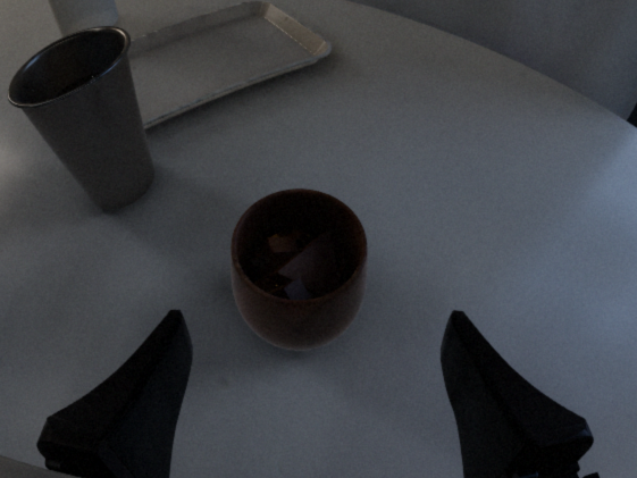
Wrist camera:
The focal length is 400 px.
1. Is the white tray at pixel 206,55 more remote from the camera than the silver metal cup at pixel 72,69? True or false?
True
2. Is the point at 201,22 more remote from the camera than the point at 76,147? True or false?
True
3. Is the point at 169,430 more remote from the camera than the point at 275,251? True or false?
False
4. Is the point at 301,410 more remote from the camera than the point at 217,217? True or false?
False
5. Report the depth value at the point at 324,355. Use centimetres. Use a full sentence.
From the viewpoint of this photo, the point at 324,355 is 24.1 cm away.
